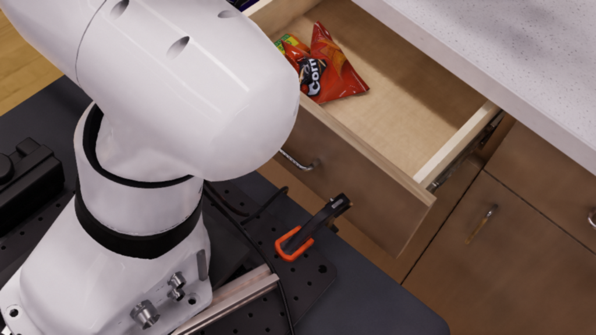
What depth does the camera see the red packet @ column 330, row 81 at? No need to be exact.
Around 1.06 meters

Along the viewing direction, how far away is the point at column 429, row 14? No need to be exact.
Around 1.01 meters

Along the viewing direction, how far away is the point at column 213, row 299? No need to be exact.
Around 0.76 meters

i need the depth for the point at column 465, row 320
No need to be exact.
Around 1.41 meters

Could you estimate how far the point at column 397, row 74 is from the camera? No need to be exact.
Around 1.14 meters

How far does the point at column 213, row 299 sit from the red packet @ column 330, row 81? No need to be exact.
Around 0.43 meters

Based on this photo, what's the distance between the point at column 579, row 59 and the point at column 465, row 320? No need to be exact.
Around 0.61 meters

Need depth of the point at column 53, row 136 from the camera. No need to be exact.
Around 0.88 meters

